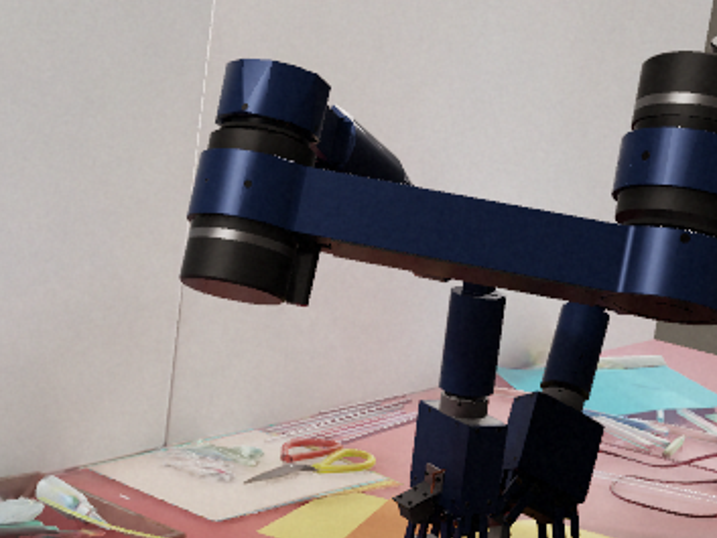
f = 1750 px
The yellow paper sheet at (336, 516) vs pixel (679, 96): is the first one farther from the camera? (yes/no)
Yes

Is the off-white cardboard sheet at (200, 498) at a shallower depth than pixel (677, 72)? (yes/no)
No

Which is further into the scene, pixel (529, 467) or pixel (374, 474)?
Pixel (374, 474)

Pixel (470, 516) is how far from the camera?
1.51m

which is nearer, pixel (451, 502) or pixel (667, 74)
Pixel (667, 74)

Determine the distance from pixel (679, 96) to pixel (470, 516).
0.49m

